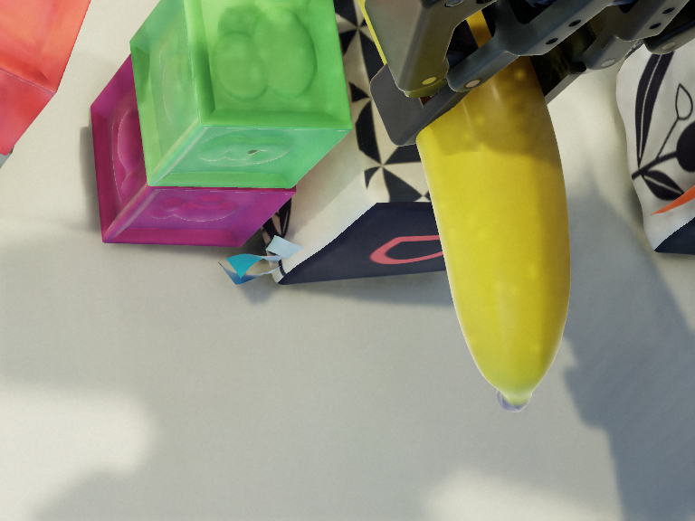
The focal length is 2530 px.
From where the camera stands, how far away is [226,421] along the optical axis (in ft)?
2.916

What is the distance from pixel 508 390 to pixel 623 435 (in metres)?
0.246

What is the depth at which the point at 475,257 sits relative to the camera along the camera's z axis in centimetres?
69.8

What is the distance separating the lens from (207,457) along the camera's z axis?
2.890 ft

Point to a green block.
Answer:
[192,61]

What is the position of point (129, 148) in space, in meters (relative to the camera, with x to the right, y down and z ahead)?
(-0.075, -0.039, 0.872)

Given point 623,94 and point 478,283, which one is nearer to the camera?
point 478,283

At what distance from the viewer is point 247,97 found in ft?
2.673

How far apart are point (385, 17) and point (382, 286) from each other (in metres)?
0.293

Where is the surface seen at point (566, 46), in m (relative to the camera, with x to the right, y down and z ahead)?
(0.061, -0.060, 0.708)

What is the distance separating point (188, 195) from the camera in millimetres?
869

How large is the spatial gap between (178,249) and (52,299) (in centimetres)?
5.3

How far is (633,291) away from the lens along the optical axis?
98.0 cm

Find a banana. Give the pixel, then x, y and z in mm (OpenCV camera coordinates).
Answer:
[522, 182], at (48, -22, 696)

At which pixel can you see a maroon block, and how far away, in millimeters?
[171, 213], 879 millimeters

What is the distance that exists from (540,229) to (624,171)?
0.307 meters

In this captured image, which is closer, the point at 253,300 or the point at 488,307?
the point at 488,307

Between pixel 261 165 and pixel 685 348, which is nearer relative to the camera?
pixel 261 165

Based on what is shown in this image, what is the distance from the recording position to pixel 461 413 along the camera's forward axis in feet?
3.048

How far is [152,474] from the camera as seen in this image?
87.0 cm
